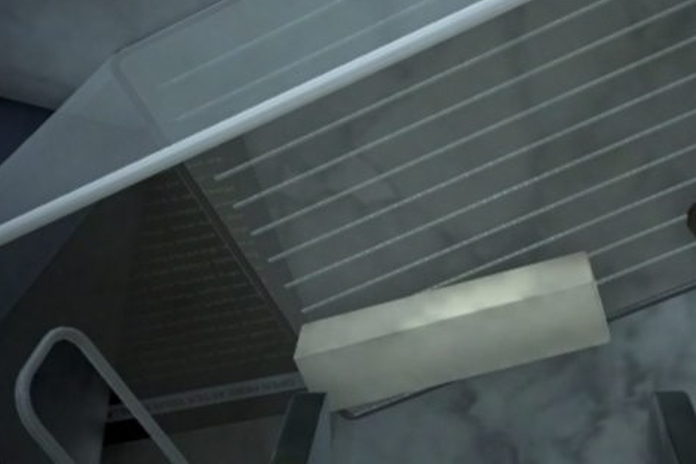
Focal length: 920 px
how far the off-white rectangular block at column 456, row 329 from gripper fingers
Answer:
93 millimeters
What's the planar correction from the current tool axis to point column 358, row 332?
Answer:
left 39 millimeters, down 32 millimeters
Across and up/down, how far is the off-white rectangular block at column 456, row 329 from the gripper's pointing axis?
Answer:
left 8 millimeters, down 29 millimeters
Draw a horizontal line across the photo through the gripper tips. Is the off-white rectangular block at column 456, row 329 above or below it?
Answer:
above
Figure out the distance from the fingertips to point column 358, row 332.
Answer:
105 millimeters
